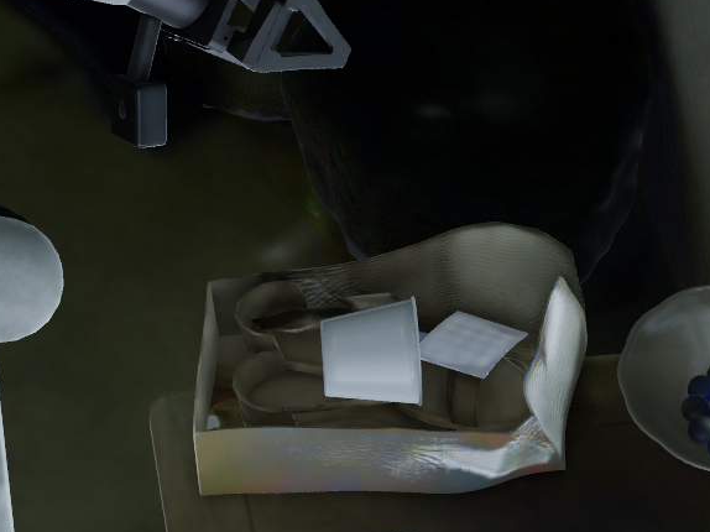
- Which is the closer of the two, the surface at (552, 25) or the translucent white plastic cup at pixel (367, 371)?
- The translucent white plastic cup at pixel (367, 371).
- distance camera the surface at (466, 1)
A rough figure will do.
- Roughly 2.7 metres.
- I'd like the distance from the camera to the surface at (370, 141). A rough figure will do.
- Roughly 2.6 metres.
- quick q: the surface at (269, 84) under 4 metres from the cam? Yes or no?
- Yes.
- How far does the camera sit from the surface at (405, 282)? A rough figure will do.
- Roughly 2.1 metres.
